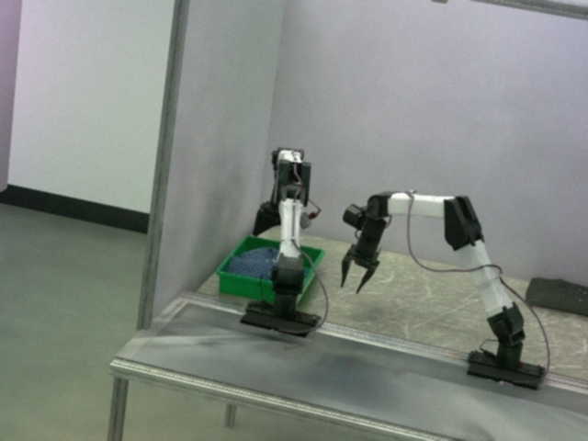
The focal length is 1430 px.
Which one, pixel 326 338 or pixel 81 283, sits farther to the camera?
pixel 81 283

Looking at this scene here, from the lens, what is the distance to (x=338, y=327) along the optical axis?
3866 mm

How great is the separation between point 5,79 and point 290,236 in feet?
4.31

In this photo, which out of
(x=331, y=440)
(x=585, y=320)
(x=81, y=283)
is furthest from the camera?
(x=81, y=283)

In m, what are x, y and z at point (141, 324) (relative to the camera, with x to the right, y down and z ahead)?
(-0.389, 0.267, 3.654)

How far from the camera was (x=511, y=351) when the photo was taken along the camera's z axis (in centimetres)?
368.9

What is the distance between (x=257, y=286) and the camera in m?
3.96

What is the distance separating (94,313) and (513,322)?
2.46 m

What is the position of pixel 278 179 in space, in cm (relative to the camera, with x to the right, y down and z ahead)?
(-4.2, -11.4, 396.9)

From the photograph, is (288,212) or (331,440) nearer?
(288,212)

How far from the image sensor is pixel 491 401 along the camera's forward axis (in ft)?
11.54

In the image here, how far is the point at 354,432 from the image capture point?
332.0 centimetres

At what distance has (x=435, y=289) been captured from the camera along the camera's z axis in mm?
4263

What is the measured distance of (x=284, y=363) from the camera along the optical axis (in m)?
3.57

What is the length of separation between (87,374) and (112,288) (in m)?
0.89

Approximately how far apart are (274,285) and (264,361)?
31.4 centimetres

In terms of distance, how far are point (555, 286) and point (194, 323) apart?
4.039 ft

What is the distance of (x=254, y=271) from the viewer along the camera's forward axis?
4.01m

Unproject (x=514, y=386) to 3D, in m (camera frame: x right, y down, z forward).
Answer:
(0.560, 0.422, 3.632)

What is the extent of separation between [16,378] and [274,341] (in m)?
1.66

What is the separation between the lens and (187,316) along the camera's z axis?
377.7 cm

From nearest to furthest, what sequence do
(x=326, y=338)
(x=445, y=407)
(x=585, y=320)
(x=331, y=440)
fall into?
(x=445, y=407), (x=326, y=338), (x=585, y=320), (x=331, y=440)
